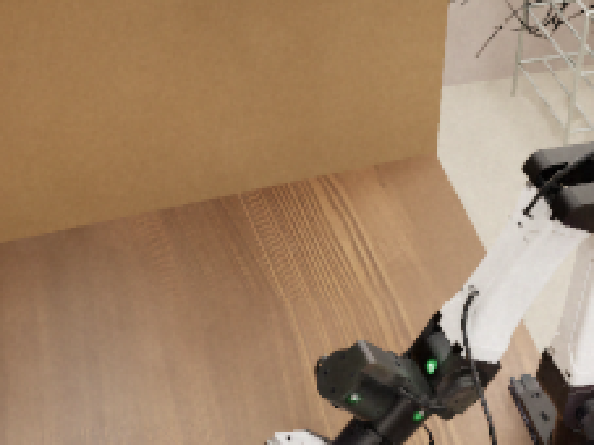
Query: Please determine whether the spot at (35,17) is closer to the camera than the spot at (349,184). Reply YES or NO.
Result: YES.
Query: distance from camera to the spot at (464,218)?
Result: 2.02 m.
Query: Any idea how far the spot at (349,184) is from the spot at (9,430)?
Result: 0.64 m.
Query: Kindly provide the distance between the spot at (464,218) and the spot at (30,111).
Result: 0.62 m.
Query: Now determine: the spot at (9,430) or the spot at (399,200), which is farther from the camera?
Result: The spot at (399,200).
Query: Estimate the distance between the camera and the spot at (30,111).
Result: 1.86 m.
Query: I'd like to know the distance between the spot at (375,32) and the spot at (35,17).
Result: 0.48 m.
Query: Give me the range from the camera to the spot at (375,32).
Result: 1.98 m.
